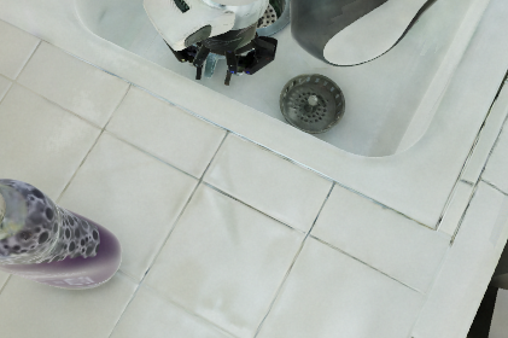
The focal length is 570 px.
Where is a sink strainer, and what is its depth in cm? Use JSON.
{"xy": [309, 110], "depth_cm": 74.4}
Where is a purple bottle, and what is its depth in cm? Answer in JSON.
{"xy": [31, 221], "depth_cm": 33.2}
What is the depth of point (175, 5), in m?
0.564
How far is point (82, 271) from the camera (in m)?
0.434
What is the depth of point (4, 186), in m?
0.334
